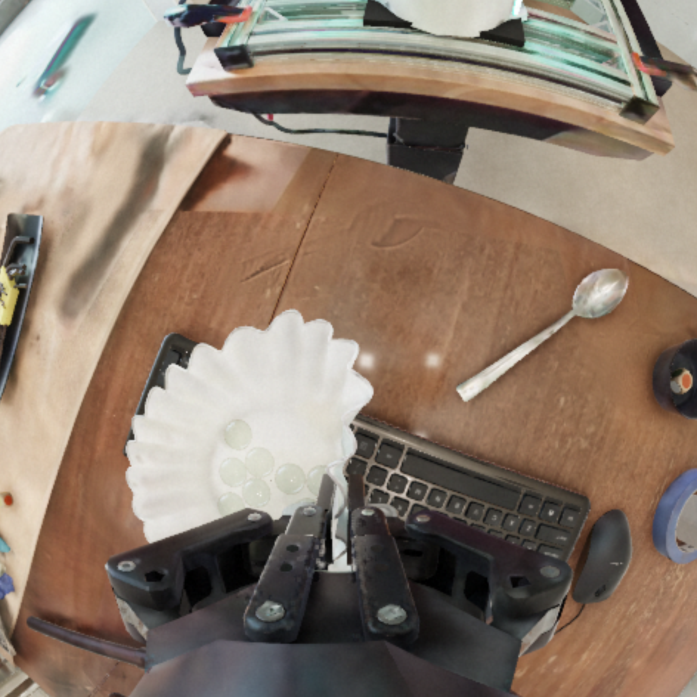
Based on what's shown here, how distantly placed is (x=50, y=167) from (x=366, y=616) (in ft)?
2.130

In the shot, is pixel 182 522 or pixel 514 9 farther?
pixel 514 9

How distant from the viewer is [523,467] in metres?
0.322

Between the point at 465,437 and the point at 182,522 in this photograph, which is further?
the point at 465,437

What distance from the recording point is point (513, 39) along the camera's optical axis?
10.84 inches

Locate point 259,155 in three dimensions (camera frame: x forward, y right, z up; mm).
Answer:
(373, -98, 210)

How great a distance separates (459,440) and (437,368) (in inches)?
2.73

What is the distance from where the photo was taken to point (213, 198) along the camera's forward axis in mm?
374

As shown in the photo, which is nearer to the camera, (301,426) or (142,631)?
(142,631)

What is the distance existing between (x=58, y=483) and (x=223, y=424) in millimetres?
355

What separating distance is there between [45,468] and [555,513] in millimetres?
585

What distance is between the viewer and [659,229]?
1.033 metres

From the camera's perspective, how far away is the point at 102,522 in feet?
1.175

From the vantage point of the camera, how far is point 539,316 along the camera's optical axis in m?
0.332

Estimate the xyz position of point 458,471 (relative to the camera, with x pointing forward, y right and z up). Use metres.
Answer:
(0.313, 0.096, -0.108)

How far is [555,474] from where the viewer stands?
12.50 inches

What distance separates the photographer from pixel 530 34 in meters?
0.309
